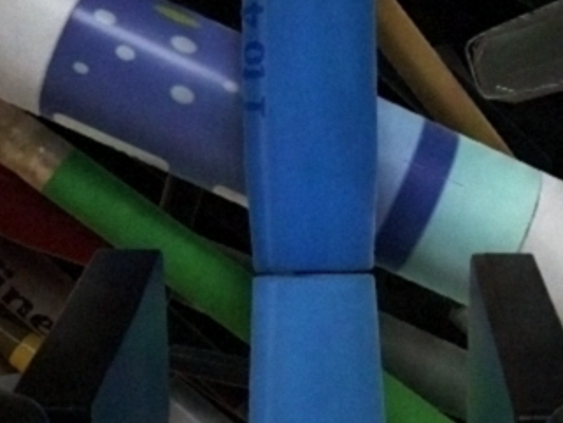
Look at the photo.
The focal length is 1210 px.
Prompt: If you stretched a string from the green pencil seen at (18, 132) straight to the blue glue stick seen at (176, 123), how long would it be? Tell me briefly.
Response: Approximately 2.8 cm.

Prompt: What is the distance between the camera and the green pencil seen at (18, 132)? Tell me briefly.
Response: Roughly 18.1 cm.

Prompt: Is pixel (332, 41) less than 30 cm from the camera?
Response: yes

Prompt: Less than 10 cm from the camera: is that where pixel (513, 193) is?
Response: no

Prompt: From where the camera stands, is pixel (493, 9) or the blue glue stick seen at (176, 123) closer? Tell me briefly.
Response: The blue glue stick seen at (176, 123), it seems.

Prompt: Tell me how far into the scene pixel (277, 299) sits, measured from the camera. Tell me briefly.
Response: Depth: 15.1 cm.

